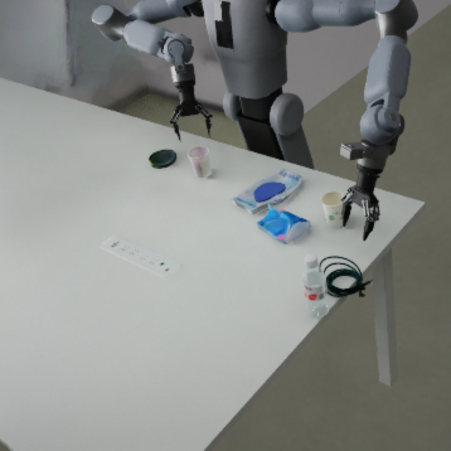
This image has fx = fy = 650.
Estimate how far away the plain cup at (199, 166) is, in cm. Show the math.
Actual span ≈ 10.3 cm
Edges: (197, 147), (201, 177)
Apparent span = √((201 − 197)² + (177 − 147)²) = 30 px
Distance = focal length × actual span / apparent span = 650 × 10.3 / 30 = 223.2 cm
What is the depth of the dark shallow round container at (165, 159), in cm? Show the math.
Actual span ≈ 10.0 cm
Edges: (148, 159), (176, 159)
Apparent span = 176 − 148 = 28 px
Distance = focal length × actual span / apparent span = 650 × 10.0 / 28 = 232.1 cm
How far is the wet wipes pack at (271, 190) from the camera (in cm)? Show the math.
Actual span ≈ 22.7 cm
Edges: (239, 207), (302, 176)
Apparent span = √((302 − 239)² + (207 − 176)²) = 70 px
Distance = focal length × actual span / apparent span = 650 × 22.7 / 70 = 210.8 cm
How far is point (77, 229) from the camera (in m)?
2.047
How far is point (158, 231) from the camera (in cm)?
198.8
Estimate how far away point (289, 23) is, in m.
1.920
